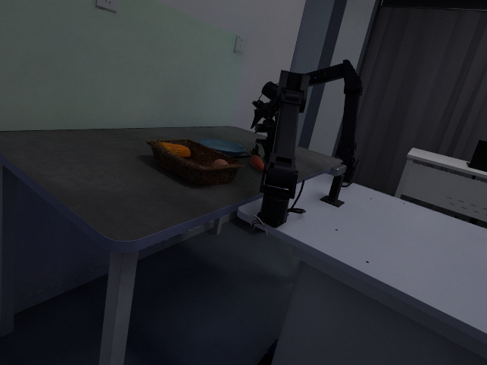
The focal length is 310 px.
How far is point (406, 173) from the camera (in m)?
2.435
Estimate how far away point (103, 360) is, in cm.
69.6
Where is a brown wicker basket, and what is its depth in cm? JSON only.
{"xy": [195, 170], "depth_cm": 84.2}
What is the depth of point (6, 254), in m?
1.051
